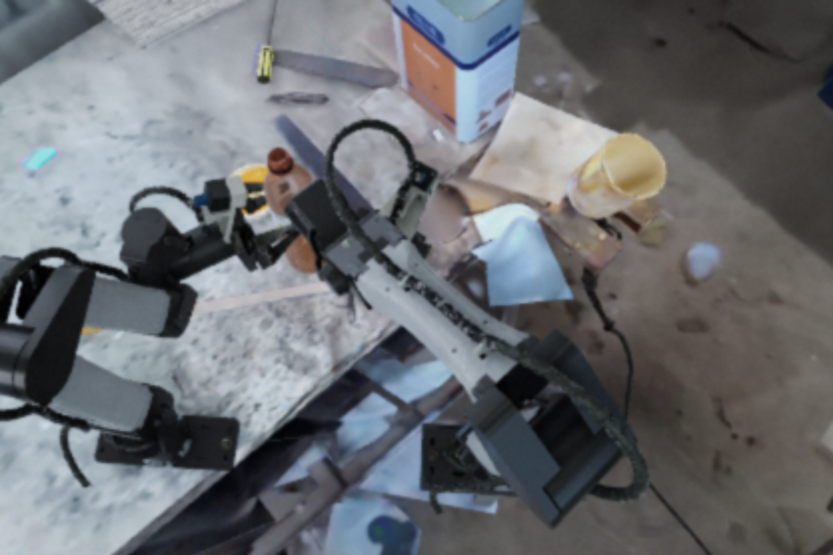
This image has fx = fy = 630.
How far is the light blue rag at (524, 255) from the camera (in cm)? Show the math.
Actual size ≈ 10.7 cm
Opposite edges: (487, 267), (549, 248)
Size in the image = √((549 - 487)² + (267 - 248)²) = 65 px
Distance from the camera = focal length × actual size / size in the image = 630 × 10.7 / 65 = 103.7 cm
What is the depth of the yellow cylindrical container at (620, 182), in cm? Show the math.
Actual size ≈ 8.8 cm
Opposite edges: (591, 157), (641, 199)
Size in the image = √((641 - 591)² + (199 - 157)²) = 65 px
Distance from the camera = focal length × actual size / size in the image = 630 × 8.8 / 65 = 85.3 cm
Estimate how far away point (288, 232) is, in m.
0.835
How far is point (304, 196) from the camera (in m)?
0.662
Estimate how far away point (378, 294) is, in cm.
55.3
